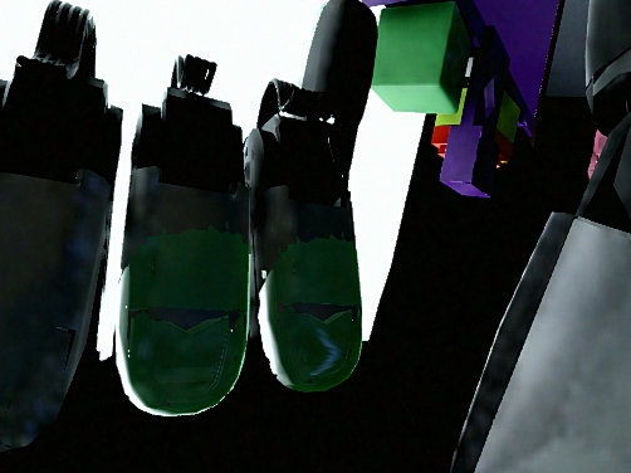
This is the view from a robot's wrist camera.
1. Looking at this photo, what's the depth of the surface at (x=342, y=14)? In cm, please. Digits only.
10.9
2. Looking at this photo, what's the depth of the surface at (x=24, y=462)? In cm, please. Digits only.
6.5
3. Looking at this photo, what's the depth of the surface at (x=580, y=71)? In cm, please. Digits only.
53.8
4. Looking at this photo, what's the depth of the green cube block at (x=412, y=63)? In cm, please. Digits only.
15.2
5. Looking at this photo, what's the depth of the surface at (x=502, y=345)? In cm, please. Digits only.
4.4
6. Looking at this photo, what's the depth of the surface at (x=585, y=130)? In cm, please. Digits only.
81.1
